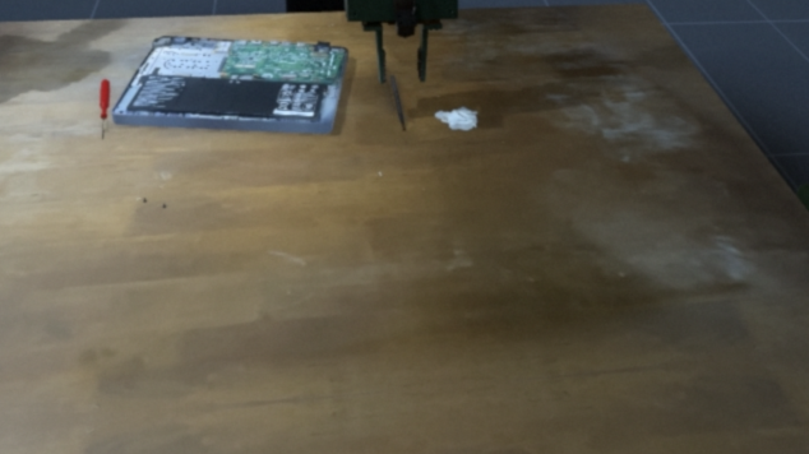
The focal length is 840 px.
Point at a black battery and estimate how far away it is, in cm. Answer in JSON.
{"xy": [157, 89], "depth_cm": 118.5}
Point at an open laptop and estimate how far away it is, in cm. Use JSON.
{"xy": [183, 59], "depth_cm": 126.9}
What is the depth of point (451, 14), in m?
1.145
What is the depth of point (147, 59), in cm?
126.3
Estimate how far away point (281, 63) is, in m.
1.264
